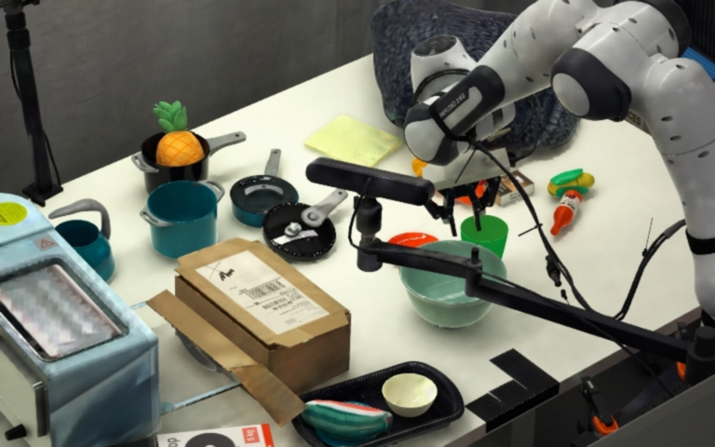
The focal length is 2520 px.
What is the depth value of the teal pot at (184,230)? 4.0m
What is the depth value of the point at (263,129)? 4.4m
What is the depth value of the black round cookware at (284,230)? 4.1m
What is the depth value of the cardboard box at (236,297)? 3.8m
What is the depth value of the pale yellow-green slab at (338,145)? 4.3m
